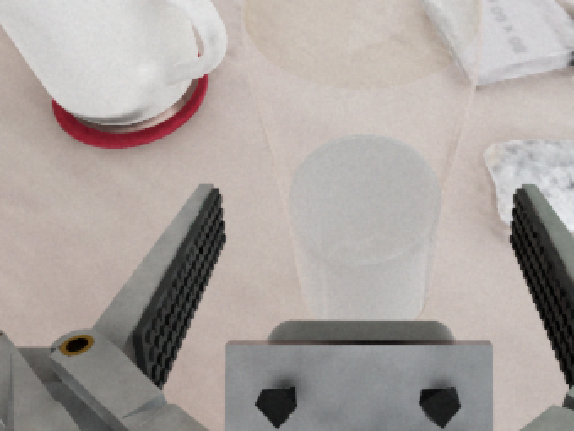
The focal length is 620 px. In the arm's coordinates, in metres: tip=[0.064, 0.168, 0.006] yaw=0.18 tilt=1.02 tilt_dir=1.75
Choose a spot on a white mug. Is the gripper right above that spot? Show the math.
White mug: at (129, 22)
Going straight down, the gripper lands at: (367, 200)
Error right in the picture ≈ -0.108 m
Error up in the picture ≈ 0.096 m
Picture right, in the arm's axes = (cos(yaw), sin(yaw)) = (cos(0.18), sin(0.18)) = (0.984, 0.179)
Picture up, in the arm's axes = (-sin(yaw), cos(yaw)) = (-0.179, 0.984)
Move = error right × picture right + error up × picture up = -0.108 × (0.984, 0.179) + 0.096 × (-0.179, 0.984) = (-0.123, 0.075) m
Target = tip + move = (0.064, 0.168) + (-0.123, 0.075) = (-0.059, 0.243) m
Distance to move = √((-0.123)² + 0.075²) = 0.144 m
Lined up (within 0.02 m)? 0.144 ≥ 0.02, so no
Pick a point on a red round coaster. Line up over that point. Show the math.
Red round coaster: at (156, 132)
Going straight down, the gripper lands at: (367, 200)
Error right in the picture ≈ -0.117 m
Error up in the picture ≈ 0.094 m
Picture right, in the arm's axes = (cos(yaw), sin(yaw)) = (cos(0.18), sin(0.18)) = (0.984, 0.179)
Picture up, in the arm's axes = (-sin(yaw), cos(yaw)) = (-0.179, 0.984)
Move = error right × picture right + error up × picture up = -0.117 × (0.984, 0.179) + 0.094 × (-0.179, 0.984) = (-0.132, 0.072) m
Target = tip + move = (0.064, 0.168) + (-0.132, 0.072) = (-0.068, 0.240) m
Distance to move = √((-0.132)² + 0.072²) = 0.150 m
Already lined up (within 0.02 m)? 0.150 ≥ 0.02, so no
